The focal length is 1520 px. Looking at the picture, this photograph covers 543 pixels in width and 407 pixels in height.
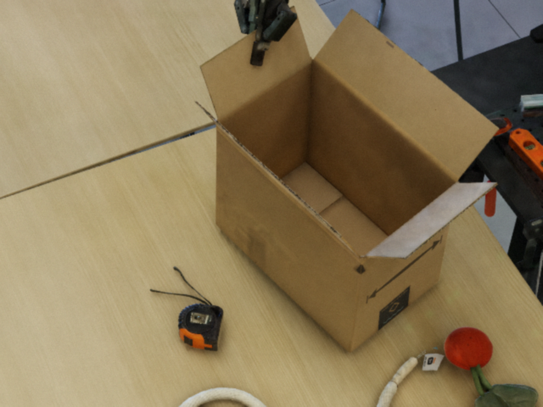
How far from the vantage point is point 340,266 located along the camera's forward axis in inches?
89.01

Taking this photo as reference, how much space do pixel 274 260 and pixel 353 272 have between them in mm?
228

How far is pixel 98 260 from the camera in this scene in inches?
99.09

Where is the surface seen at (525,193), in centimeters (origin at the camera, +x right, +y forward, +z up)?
(43.2, 257.9, 1.7)

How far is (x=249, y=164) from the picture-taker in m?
2.319

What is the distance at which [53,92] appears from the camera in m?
2.750

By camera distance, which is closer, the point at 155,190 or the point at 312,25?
the point at 155,190

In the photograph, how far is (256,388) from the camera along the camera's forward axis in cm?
236.5

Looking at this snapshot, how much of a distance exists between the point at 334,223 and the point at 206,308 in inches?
11.20

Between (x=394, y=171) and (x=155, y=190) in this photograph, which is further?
(x=155, y=190)

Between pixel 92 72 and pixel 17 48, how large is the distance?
0.156 m

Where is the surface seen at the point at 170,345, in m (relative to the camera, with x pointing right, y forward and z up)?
(-0.160, 2.414, -0.226)

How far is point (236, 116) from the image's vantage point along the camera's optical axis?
2366 millimetres

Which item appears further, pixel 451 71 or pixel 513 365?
pixel 451 71

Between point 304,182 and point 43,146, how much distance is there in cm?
46.7

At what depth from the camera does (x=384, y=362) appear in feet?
7.863

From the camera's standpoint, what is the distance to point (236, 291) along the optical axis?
248.0 cm
